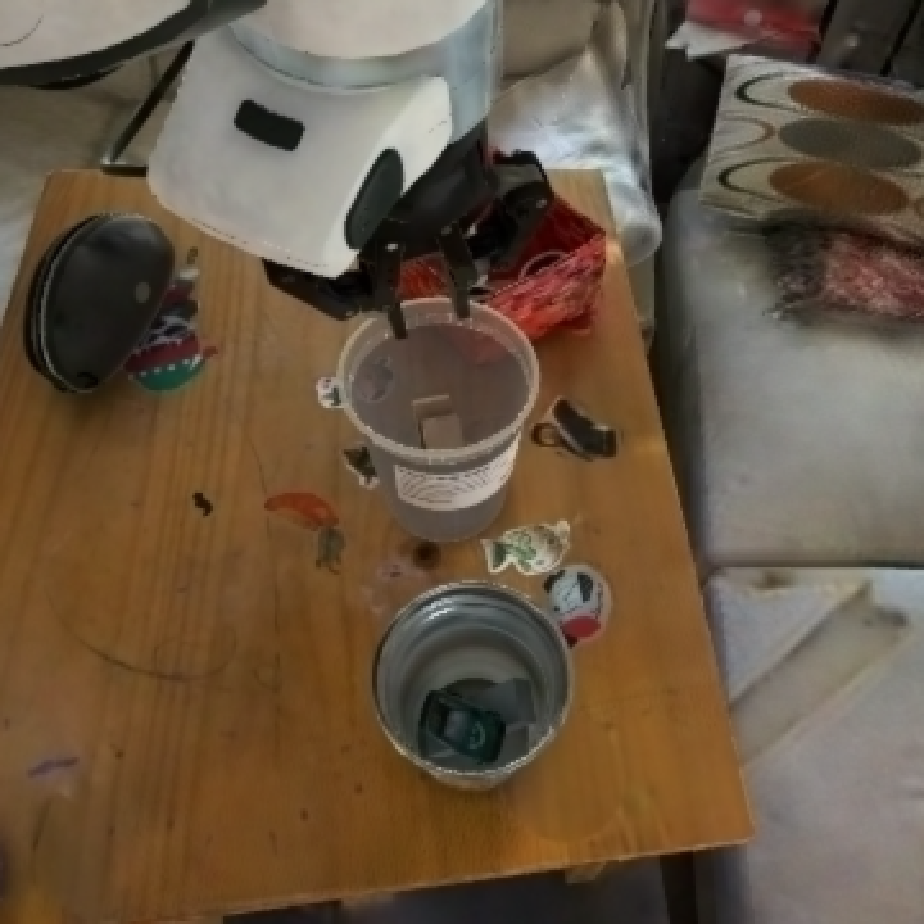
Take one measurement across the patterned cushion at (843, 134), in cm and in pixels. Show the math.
Actual span ≈ 28.0 cm
Endpoints: (826, 230), (855, 72)
Span in pixels = √((855 − 826)² + (230 − 72)²) = 161 px
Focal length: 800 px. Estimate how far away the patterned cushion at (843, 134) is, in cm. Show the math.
Depth = focal length × actual span / span in pixels = 800 × 28.0 / 161 = 139.1 cm
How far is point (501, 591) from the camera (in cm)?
41.7
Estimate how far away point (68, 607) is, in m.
0.513
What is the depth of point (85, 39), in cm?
18.0
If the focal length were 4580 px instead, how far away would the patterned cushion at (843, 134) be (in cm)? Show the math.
Depth = focal length × actual span / span in pixels = 4580 × 28.0 / 161 = 796.5 cm
